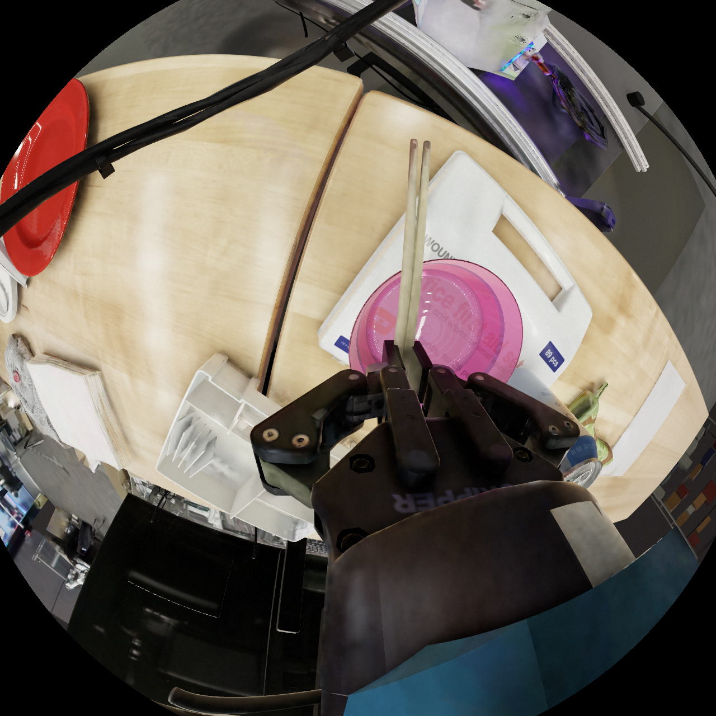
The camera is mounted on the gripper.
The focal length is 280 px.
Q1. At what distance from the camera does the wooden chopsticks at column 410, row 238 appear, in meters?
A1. 0.129

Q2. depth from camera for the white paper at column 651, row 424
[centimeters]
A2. 34.5

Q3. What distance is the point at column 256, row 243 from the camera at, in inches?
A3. 7.9

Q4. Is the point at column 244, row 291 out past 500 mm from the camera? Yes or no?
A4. No.

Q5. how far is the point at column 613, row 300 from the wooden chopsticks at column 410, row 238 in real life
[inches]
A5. 11.8

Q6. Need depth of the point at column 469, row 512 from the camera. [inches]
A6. 1.5

